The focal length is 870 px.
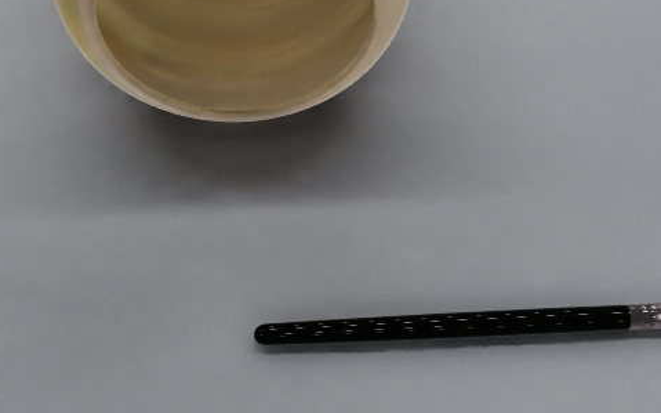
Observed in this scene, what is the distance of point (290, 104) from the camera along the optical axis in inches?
10.63

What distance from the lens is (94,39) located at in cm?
24.1

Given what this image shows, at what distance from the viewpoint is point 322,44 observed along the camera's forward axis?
11.43 inches

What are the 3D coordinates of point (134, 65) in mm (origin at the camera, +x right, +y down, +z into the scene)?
(-63, -45, 279)

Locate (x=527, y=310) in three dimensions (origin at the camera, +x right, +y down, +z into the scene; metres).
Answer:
(0.053, 0.027, 0.237)

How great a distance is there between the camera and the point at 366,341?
23.5 cm

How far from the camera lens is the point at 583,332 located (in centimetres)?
23.8

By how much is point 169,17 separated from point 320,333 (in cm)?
13.4

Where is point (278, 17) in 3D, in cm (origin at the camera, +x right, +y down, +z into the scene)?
(-1.9, -6.8, 31.2)

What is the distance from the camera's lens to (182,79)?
289mm

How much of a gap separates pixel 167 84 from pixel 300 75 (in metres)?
0.044

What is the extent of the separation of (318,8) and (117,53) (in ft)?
0.241

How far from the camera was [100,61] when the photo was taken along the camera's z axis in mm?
250

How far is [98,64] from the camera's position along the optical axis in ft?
0.825

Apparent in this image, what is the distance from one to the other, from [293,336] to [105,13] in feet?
0.389

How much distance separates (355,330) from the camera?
23.3cm
